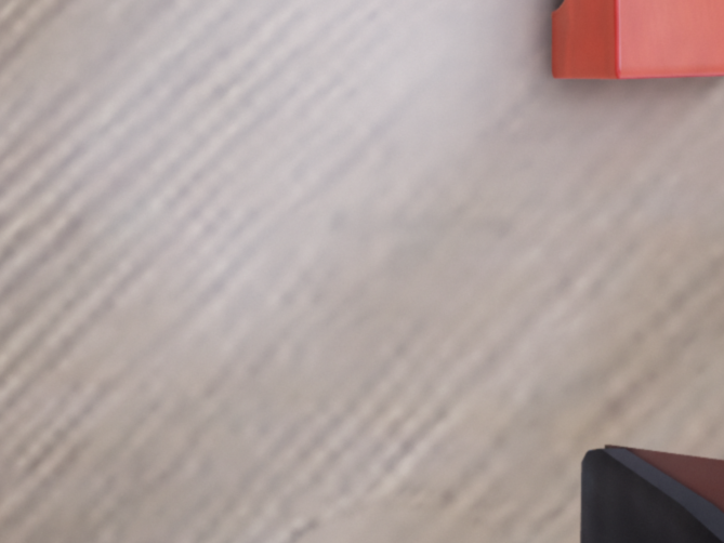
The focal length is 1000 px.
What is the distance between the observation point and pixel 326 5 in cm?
15.6

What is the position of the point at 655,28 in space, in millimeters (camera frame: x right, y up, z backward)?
(38, 32, -132)

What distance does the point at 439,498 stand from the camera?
174 mm

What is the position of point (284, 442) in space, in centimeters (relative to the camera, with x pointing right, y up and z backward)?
(-1.3, -2.9, -16.9)

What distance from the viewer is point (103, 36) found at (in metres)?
0.15

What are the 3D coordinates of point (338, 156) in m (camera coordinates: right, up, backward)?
(-0.004, 0.019, -0.161)

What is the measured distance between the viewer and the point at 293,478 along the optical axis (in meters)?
0.17

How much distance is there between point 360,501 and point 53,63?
89mm

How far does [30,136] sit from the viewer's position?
0.15 metres

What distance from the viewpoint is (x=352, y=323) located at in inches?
6.55

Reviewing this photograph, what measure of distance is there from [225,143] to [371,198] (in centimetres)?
2.5

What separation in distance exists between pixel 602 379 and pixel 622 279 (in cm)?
1.7

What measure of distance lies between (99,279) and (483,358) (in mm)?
65

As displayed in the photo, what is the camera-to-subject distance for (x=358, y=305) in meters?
0.17

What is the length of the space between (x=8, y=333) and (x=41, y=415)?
15 mm

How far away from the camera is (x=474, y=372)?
0.17 meters

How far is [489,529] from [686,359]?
0.142 ft

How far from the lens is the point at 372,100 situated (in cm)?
16.0
